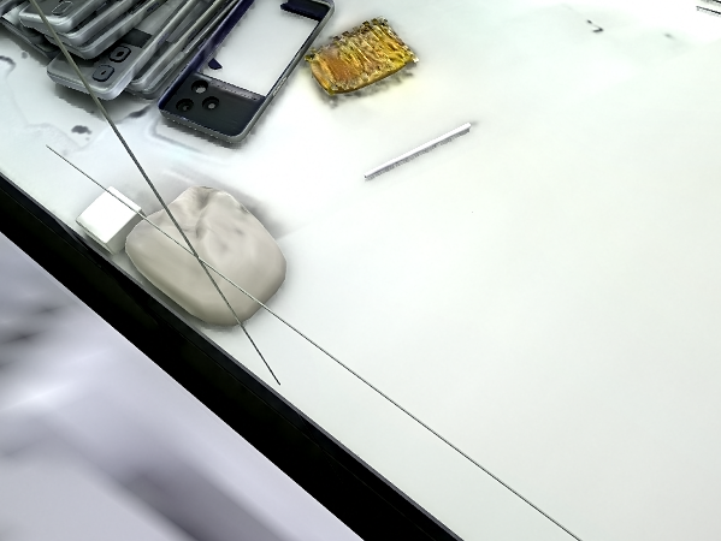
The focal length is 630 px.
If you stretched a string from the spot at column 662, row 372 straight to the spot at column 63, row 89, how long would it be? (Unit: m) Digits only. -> 0.532
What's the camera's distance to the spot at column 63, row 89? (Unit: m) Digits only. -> 0.553
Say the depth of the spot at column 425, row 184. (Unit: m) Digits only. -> 0.479
